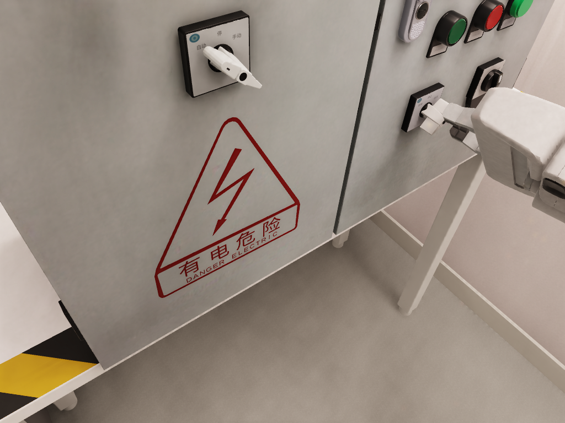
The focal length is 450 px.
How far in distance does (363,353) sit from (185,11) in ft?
4.004

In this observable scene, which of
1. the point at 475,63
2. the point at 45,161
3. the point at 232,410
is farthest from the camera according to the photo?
the point at 232,410

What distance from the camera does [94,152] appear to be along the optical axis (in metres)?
0.307

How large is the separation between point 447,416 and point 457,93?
38.70 inches

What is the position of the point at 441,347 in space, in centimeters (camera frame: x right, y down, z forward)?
(47.8, 41.0, 135.6)

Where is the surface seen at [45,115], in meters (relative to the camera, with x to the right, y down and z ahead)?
(-0.142, -0.057, 0.271)

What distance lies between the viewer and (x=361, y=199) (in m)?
0.599

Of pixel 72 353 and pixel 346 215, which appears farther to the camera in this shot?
pixel 346 215

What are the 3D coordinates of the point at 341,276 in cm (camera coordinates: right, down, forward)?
(19.7, 21.9, 151.3)

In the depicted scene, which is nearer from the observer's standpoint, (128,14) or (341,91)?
(128,14)

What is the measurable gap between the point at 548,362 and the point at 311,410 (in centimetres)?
68.5

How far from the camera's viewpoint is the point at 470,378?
1296 millimetres

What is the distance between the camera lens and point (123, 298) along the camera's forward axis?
1.396ft

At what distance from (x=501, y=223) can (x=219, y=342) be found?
86.2 cm

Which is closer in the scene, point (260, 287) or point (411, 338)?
point (411, 338)

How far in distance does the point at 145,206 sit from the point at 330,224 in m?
0.284

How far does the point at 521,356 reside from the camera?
1.347 m

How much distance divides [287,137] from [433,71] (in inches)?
8.10

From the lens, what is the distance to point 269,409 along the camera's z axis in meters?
1.215

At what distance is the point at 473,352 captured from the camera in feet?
4.430

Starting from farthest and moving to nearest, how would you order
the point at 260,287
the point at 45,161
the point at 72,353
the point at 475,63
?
the point at 260,287, the point at 475,63, the point at 72,353, the point at 45,161

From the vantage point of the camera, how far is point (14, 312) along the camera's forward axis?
529 millimetres

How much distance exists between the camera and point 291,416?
1206 mm
